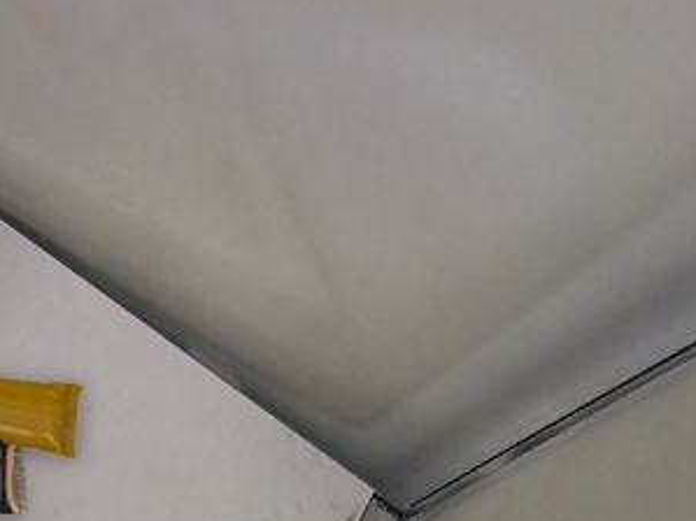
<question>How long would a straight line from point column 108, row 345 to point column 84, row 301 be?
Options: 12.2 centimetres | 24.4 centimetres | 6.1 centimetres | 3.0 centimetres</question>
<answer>6.1 centimetres</answer>
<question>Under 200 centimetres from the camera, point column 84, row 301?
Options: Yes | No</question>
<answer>Yes</answer>
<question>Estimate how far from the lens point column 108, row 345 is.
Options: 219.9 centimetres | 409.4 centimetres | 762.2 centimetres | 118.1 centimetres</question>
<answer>118.1 centimetres</answer>
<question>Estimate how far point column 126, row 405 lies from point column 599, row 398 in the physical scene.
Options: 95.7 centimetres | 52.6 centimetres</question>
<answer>52.6 centimetres</answer>
